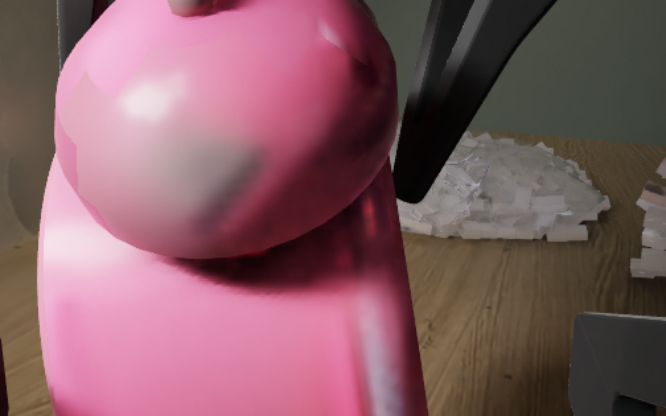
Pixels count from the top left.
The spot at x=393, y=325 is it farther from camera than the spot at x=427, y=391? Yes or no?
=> no
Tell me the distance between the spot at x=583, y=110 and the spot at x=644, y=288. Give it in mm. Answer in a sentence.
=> The spot at x=583, y=110 and the spot at x=644, y=288 are 673 mm apart.
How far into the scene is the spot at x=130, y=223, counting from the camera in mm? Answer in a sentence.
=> In camera coordinates, the spot at x=130, y=223 has a depth of 84 mm.
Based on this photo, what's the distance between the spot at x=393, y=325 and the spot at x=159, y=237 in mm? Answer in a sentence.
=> The direct distance between the spot at x=393, y=325 and the spot at x=159, y=237 works out to 33 mm.
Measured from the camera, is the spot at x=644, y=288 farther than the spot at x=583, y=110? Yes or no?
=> no
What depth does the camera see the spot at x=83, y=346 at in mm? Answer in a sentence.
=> From the lens, the spot at x=83, y=346 is about 95 mm away.
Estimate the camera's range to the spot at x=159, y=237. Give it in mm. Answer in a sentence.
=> The spot at x=159, y=237 lies at roughly 84 mm from the camera.
